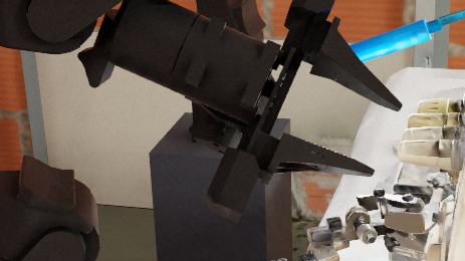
### What's the physical length of the cream tension knob at column 409, row 153?
28mm

### Exceeds 30mm in width: the cream tension knob at column 409, row 153?
no

### Estimate the distance between the camera and the metal sewing machine mechanism at column 334, row 240.
747mm

